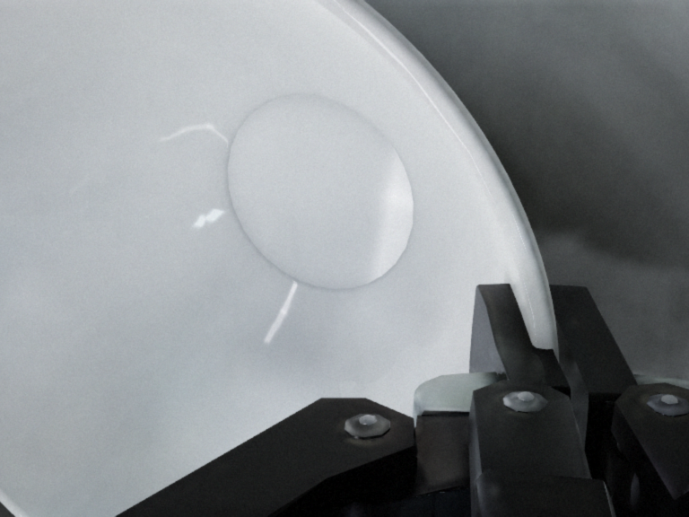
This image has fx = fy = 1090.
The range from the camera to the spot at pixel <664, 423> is 4.7 in.
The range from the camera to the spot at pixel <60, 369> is 8.6 in.
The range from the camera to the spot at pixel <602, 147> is 7.5 in.
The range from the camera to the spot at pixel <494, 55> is 7.5 in.
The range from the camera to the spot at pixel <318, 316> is 8.8 in.
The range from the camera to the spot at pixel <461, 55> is 7.7 in.
